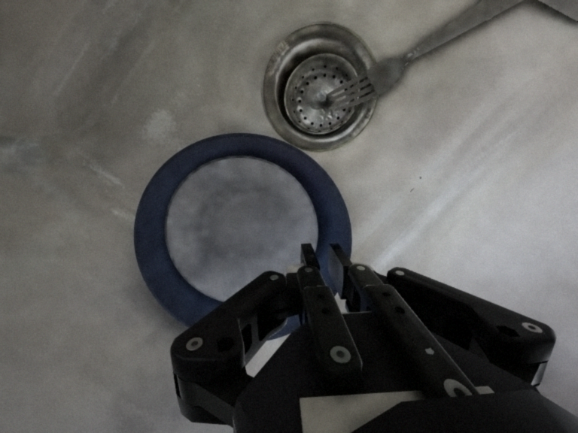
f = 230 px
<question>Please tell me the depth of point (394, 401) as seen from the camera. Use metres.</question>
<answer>0.058</answer>
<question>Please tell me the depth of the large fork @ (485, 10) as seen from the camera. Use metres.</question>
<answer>0.202</answer>
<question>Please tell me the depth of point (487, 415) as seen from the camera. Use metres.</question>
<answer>0.034</answer>
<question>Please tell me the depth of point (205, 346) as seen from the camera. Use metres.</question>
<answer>0.074</answer>
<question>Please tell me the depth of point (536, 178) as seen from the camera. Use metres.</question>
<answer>0.190</answer>
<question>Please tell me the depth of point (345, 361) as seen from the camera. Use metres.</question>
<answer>0.063</answer>
